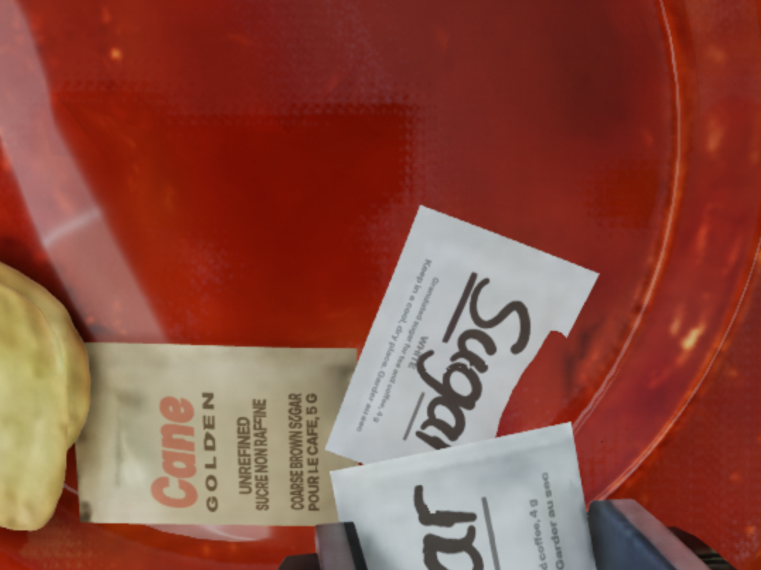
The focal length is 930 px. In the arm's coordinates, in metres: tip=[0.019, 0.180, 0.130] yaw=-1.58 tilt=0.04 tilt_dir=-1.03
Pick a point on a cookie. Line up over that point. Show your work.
Cookie: at (9, 311)
Spot straight below the gripper: (404, 478)
Offset right in the picture ≈ -0.077 m
Offset up in the picture ≈ 0.045 m
Picture right, in the arm's axes = (cos(yaw), sin(yaw)) = (cos(-1.58), sin(-1.58)) = (-0.009, -1.000)
Picture up, in the arm's axes = (-sin(yaw), cos(yaw)) = (1.000, -0.009)
Move = offset right * picture right + offset up * picture up = -0.077 * (-0.009, -1.000) + 0.045 * (1.000, -0.009) = (0.046, 0.077) m
Target = tip + move = (0.019, 0.180) + (0.046, 0.077) = (0.065, 0.257) m
Length of the move = sqrt(0.046^2 + 0.077^2) = 0.090 m
Lined up before the move (within 0.02 m)? 0.090 >= 0.02, so no
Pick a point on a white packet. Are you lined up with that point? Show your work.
White packet: at (495, 324)
Spot straight below the gripper: (404, 478)
Offset right in the picture ≈ 0.021 m
Offset up in the picture ≈ 0.032 m
Picture right, in the arm's axes = (cos(yaw), sin(yaw)) = (cos(-1.58), sin(-1.58)) = (-0.009, -1.000)
Picture up, in the arm's axes = (-sin(yaw), cos(yaw)) = (1.000, -0.009)
Move = offset right * picture right + offset up * picture up = 0.021 * (-0.009, -1.000) + 0.032 * (1.000, -0.009) = (0.032, -0.021) m
Target = tip + move = (0.019, 0.180) + (0.032, -0.021) = (0.051, 0.159) m
Length of the move = sqrt(0.032^2 + (-0.021)^2) = 0.038 m
Lined up (within 0.02 m)? 0.038 >= 0.02, so no
